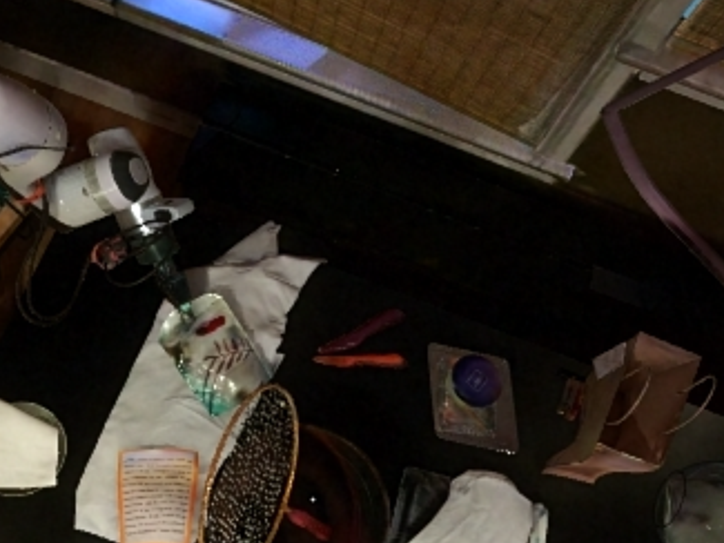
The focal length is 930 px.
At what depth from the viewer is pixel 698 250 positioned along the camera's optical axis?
76.0 cm

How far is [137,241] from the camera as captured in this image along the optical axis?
1580mm

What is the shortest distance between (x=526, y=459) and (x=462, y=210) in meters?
0.73

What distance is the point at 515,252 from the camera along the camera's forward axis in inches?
89.67

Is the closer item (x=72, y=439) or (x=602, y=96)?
(x=72, y=439)

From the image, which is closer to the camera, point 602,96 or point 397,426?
point 397,426

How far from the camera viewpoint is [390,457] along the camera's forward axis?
5.672 feet

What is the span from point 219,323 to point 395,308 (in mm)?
367

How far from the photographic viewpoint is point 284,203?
7.292 feet

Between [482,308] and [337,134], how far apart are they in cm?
71.7

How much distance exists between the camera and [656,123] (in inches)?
81.52

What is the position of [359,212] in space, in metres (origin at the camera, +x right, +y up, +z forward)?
(-0.007, 0.140, 2.248)

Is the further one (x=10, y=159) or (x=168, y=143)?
(x=168, y=143)

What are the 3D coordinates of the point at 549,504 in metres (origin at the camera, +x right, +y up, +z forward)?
(0.350, -0.438, 1.747)

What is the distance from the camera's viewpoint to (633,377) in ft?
5.84

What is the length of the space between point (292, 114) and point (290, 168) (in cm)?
14.8

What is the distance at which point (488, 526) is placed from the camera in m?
1.63
